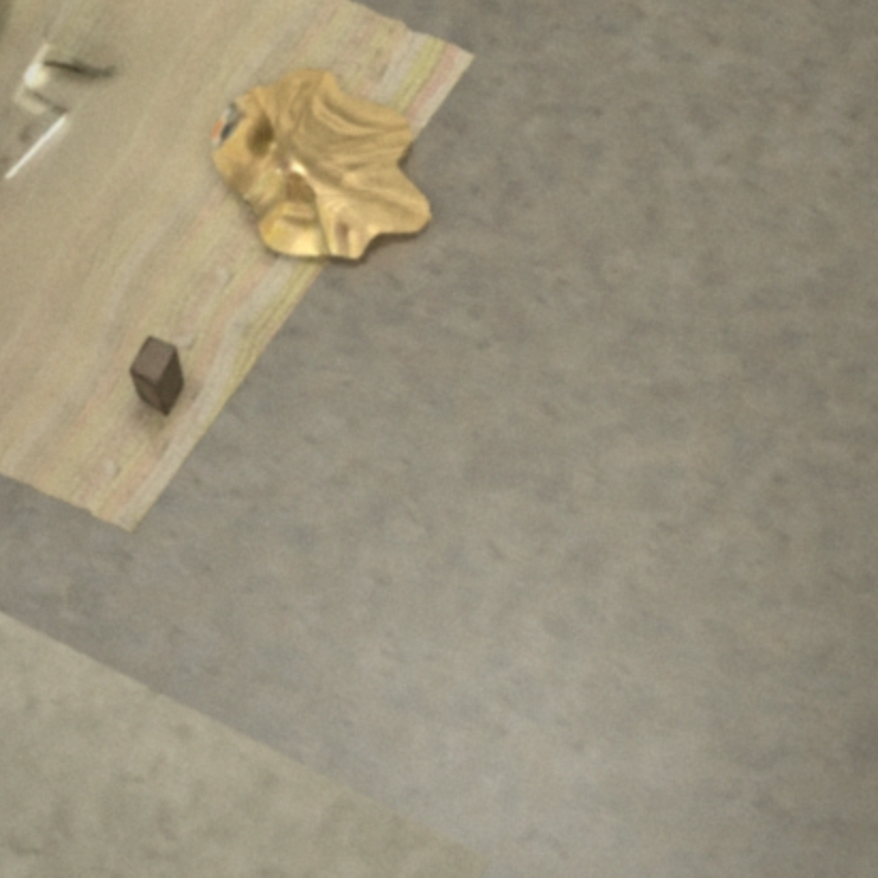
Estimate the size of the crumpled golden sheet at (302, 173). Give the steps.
Actual span ≈ 16.3 cm
Endpoints: (243, 200), (410, 126)
Apparent span = √((410 - 243)² + (200 - 126)²) = 183 px
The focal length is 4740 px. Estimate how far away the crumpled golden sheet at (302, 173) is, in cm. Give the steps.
Distance = focal length · actual span / apparent span = 4740 · 16.3 / 183 = 422.2 cm
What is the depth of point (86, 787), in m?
3.732
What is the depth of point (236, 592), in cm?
381.7
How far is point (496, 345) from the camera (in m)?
3.925
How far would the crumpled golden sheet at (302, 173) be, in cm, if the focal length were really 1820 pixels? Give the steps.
Distance = focal length · actual span / apparent span = 1820 · 16.3 / 183 = 162.1 cm
